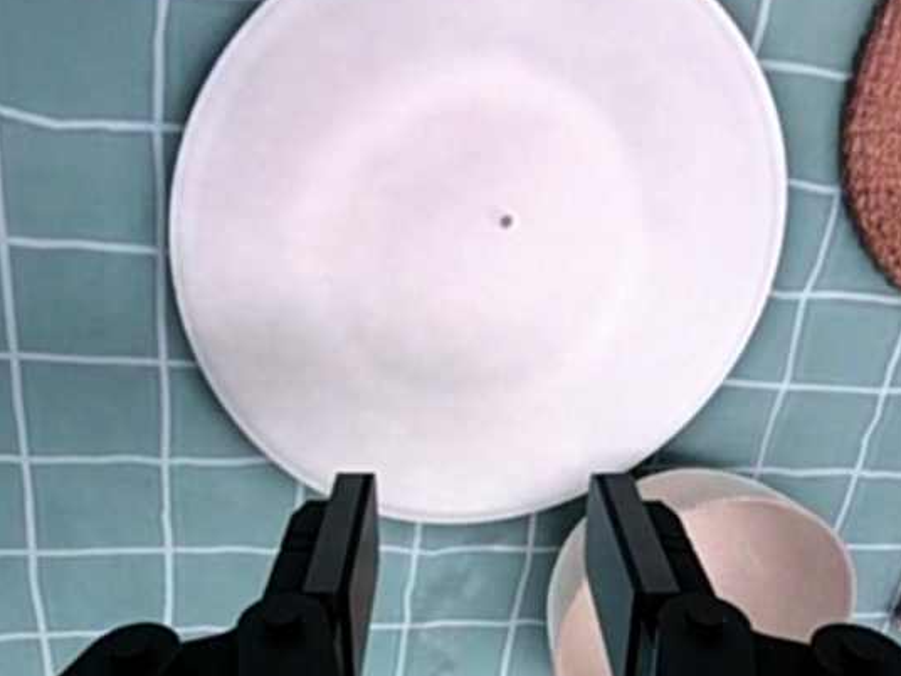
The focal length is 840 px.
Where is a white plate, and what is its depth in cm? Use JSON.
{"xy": [540, 158], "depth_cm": 27.9}
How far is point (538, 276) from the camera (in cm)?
29.6
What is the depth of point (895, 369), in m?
0.344
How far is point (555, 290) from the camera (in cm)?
30.0
